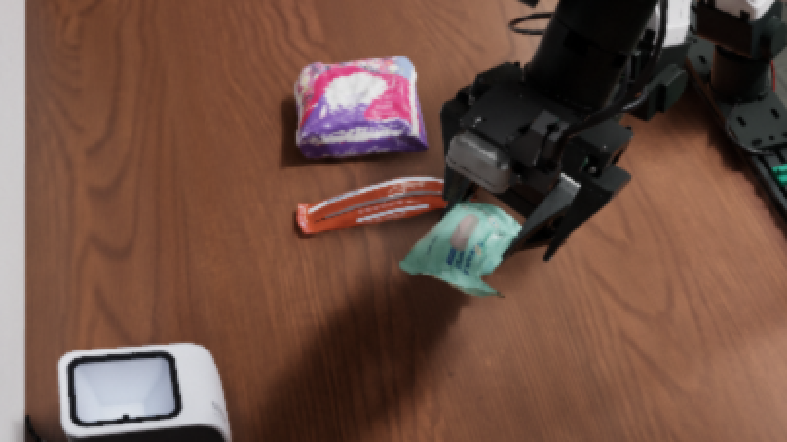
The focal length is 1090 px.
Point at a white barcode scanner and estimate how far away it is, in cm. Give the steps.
Location: (127, 425)
Endpoints: (62, 425), (221, 386)
Span in the image = sqrt((221 - 62)**2 + (425 - 386)**2) = 164 px
True span ~ 13.8 cm
Distance = focal length * true span / span in the image = 1090 * 13.8 / 164 = 91.7 cm
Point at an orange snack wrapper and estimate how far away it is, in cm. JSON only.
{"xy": [392, 205], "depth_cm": 113.9}
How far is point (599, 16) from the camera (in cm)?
66.7
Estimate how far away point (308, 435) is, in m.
0.970
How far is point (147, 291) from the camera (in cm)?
109.0
